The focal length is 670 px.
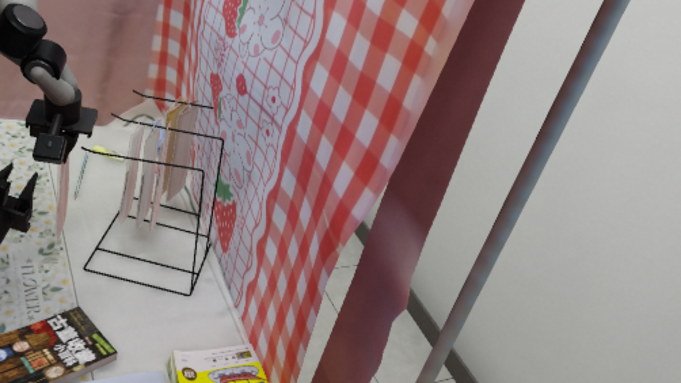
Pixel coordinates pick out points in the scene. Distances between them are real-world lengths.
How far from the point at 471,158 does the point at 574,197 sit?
446 mm

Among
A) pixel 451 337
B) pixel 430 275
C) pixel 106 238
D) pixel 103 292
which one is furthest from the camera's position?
pixel 430 275

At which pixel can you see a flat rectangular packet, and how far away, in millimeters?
[61, 185], 1210 millimeters

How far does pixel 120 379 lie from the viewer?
3.593ft

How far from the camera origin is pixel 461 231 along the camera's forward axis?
230.1 centimetres

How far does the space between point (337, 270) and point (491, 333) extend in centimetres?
71.0

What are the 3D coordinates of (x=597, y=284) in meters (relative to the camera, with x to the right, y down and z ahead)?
(0.699, 0.252, 1.818)

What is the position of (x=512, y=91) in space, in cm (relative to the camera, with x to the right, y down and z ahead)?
(53.1, -30.8, 205.7)

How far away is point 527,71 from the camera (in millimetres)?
1999

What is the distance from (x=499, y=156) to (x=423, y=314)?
0.709 meters

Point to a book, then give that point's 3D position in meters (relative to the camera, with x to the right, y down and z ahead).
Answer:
[67,345], at (-0.462, 0.260, 1.141)

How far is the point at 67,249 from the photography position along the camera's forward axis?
134.2cm

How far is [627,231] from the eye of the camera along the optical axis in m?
1.726

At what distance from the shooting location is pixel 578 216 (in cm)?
186.1

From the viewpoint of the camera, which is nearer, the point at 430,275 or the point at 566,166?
the point at 566,166

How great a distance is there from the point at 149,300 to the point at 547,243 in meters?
1.187

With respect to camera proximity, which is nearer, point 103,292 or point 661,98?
point 103,292

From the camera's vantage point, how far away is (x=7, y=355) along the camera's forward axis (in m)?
1.100

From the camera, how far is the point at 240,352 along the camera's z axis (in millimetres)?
1231
